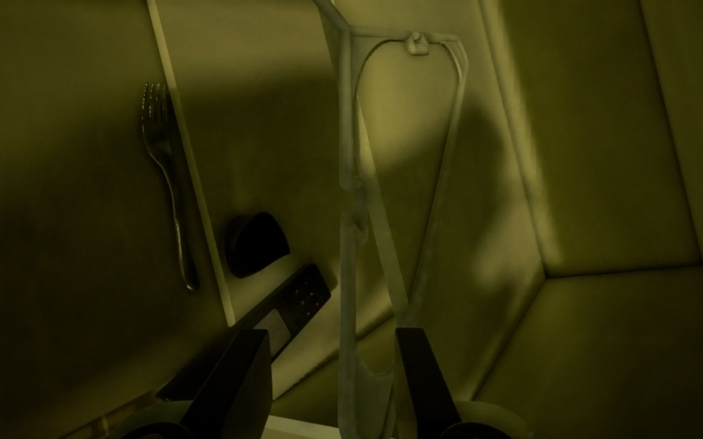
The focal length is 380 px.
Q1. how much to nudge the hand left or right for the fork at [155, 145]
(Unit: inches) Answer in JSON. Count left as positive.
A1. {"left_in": 6.5}

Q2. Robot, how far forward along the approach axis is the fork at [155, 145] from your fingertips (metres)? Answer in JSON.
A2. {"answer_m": 0.243}

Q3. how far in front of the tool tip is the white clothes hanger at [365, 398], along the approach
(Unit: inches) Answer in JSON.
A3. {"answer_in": 3.0}

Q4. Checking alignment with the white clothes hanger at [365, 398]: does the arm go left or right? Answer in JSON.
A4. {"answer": "right"}

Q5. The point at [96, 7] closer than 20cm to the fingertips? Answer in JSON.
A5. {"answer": false}

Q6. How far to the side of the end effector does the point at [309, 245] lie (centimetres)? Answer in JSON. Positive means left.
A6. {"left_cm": 4.4}

